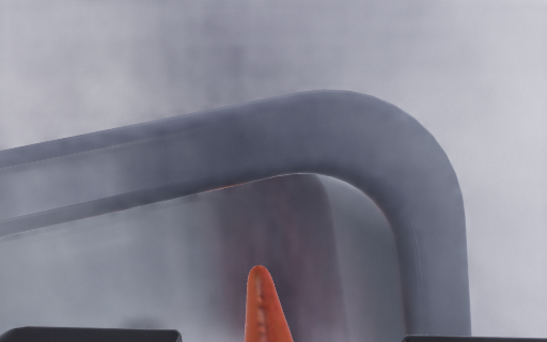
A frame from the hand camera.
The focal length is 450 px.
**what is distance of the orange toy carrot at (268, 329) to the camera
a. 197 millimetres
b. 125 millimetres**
b

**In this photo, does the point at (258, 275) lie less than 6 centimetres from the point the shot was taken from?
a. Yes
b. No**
b

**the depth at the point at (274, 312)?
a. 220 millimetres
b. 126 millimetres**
b

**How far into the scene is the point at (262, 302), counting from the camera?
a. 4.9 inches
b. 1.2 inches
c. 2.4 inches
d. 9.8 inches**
a

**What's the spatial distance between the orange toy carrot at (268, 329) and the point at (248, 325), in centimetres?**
0.7 centimetres.

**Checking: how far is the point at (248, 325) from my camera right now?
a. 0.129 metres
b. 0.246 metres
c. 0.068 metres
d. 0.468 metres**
a

